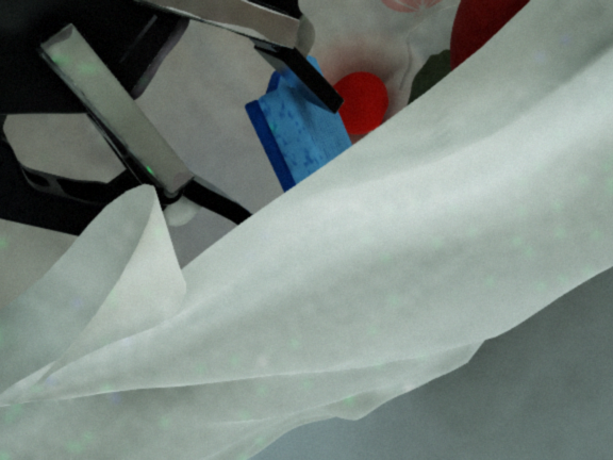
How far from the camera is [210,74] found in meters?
0.35

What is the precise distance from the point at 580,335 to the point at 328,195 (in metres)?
0.12

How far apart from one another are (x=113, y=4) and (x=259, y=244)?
0.10 m

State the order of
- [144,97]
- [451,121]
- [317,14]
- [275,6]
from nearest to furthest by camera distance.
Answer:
[451,121] → [275,6] → [144,97] → [317,14]

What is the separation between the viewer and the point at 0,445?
0.464ft

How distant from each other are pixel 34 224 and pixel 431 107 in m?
0.13

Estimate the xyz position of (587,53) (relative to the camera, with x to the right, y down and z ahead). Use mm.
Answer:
(52, -32, 101)

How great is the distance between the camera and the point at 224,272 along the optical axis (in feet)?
0.39

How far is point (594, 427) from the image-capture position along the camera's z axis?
16.9 cm

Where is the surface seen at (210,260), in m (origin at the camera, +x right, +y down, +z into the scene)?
(-0.023, 0.007, 0.136)

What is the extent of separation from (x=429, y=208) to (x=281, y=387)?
2.98 inches

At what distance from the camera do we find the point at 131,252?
5.91 inches

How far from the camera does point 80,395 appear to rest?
10.1cm

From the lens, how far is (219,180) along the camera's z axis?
1.135ft

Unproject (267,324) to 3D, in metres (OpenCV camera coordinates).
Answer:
(-0.006, 0.015, 0.088)

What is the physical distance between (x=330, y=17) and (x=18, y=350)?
0.29 m

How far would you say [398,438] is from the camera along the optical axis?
0.27 meters

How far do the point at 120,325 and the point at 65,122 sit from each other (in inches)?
7.86

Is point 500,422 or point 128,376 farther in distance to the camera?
point 500,422

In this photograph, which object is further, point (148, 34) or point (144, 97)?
point (144, 97)

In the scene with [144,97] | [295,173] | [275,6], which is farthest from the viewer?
[144,97]

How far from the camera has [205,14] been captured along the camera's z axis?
0.569 feet

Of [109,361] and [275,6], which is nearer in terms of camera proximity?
[109,361]
